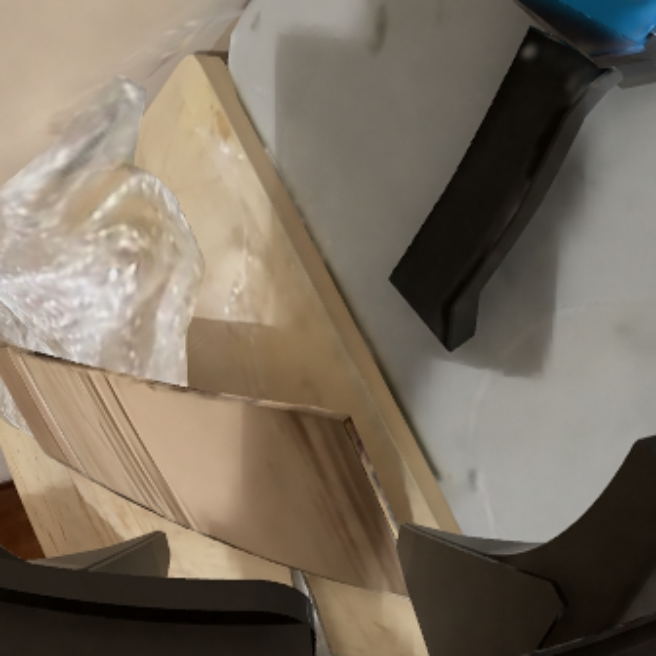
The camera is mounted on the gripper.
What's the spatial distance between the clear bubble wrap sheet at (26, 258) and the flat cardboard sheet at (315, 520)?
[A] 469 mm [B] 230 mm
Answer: B
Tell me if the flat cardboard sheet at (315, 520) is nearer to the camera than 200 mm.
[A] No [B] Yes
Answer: A
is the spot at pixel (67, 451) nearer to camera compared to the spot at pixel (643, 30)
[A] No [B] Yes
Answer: A
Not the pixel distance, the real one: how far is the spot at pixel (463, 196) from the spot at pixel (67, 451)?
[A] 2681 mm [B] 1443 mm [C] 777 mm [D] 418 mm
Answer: D
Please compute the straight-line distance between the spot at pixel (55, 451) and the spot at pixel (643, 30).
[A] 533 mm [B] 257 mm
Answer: A
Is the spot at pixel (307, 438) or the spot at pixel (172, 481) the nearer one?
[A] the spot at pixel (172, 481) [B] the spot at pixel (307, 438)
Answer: B
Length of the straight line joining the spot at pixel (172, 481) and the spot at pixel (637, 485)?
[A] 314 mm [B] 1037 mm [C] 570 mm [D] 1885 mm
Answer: A
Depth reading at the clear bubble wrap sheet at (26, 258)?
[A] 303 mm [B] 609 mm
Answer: A
